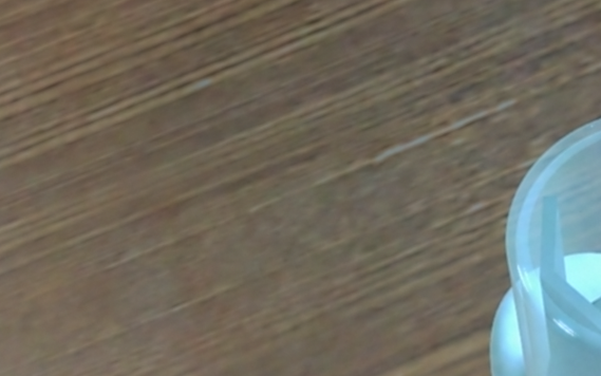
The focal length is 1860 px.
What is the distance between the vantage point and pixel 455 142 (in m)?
0.366

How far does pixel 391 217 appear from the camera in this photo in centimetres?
35.8

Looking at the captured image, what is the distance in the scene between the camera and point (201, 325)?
1.154 ft

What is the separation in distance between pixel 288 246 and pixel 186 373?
3.2 cm

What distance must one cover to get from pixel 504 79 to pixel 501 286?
4.9 centimetres

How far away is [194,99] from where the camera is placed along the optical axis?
383 mm

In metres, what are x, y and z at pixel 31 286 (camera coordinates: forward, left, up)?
(0.364, 0.052, -0.019)

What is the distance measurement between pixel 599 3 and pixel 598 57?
0.046ft

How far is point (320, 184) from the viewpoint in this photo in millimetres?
366

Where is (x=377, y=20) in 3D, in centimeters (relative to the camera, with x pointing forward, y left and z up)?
(38.7, -1.6, 3.5)

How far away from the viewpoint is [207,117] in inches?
14.96

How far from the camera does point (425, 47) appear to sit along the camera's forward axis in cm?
38.1

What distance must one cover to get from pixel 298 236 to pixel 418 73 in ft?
0.145

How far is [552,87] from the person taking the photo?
0.369 metres

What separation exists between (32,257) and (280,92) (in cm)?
6.0

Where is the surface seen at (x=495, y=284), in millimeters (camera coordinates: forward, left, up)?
(345, -36, -18)

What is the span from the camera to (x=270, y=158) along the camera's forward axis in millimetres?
371
